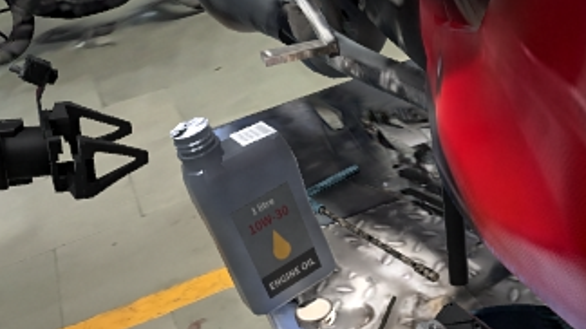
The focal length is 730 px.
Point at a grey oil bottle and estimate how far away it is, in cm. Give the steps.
Pixel: (257, 212)
Opposite edges: (206, 228), (301, 180)
Size in pixels = √((301 - 206)² + (228 - 180)²) = 106 px
Physical size ≈ 11.2 cm
Depth = focal length × physical size / size in pixels = 730 × 11.2 / 106 = 77.1 cm
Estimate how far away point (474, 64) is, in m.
0.46
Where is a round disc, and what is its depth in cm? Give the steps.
Pixel: (321, 313)
Opposite edges: (295, 313), (334, 313)
Size in pixels = 334 - 295 = 39 px
Physical size ≈ 4.4 cm
Depth = focal length × physical size / size in pixels = 730 × 4.4 / 39 = 82.4 cm
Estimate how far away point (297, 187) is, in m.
0.77
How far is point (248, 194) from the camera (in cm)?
74.5
